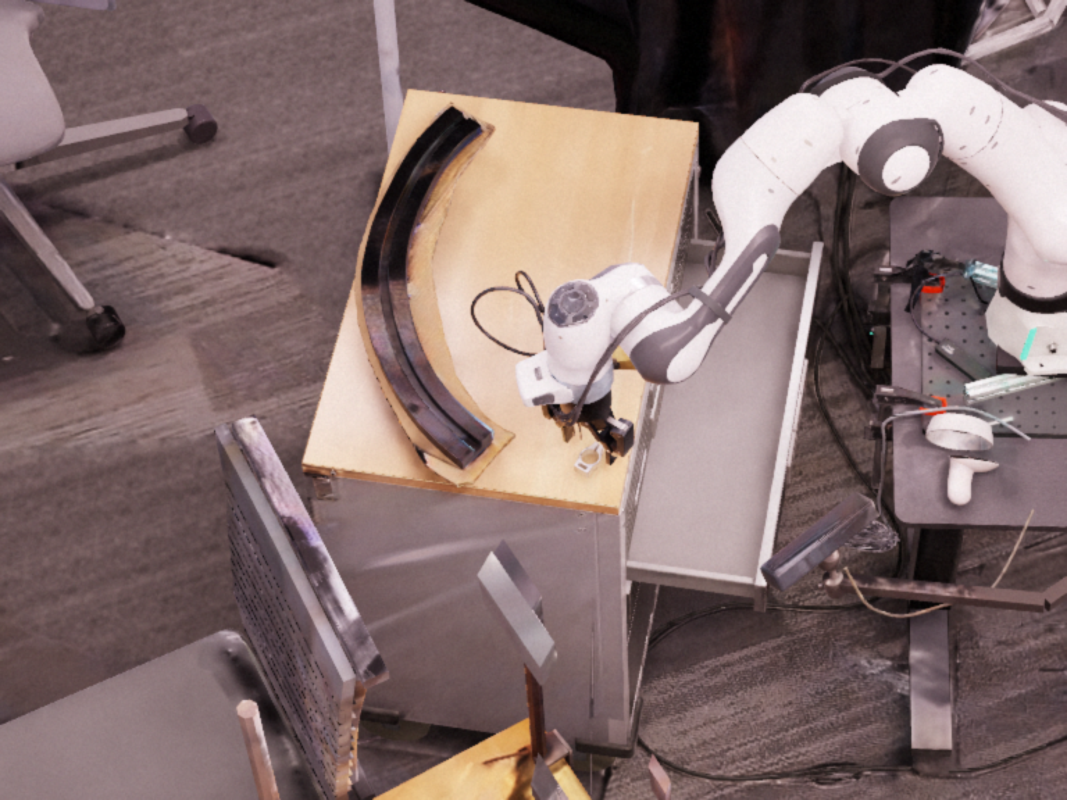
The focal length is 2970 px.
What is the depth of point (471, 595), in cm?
442.1
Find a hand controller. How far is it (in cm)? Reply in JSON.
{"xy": [957, 440], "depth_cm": 432.4}
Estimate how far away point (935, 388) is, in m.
4.378
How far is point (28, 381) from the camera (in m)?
5.412
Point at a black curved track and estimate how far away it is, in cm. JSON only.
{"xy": [407, 338], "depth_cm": 424.0}
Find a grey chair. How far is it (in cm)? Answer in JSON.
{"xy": [27, 125], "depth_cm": 511.5}
